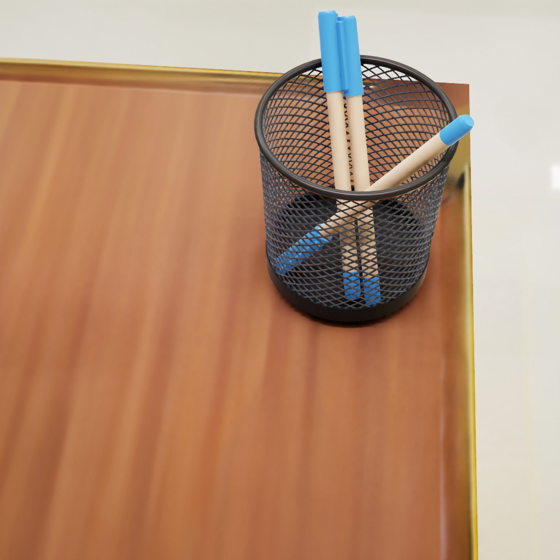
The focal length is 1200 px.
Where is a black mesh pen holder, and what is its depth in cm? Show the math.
Position in the image: (322, 291)
Endpoints: (261, 173), (436, 217)
Apparent span = sqrt((436 - 261)^2 + (217 - 173)^2) = 180 px
Actual span ≈ 8.4 cm
Distance from the camera = focal length * actual span / apparent span = 1200 * 8.4 / 180 = 56.0 cm
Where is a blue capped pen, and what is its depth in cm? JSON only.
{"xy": [349, 67], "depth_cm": 56.0}
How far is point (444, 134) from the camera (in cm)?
51.4
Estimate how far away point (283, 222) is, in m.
0.553
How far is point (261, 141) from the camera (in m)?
0.533
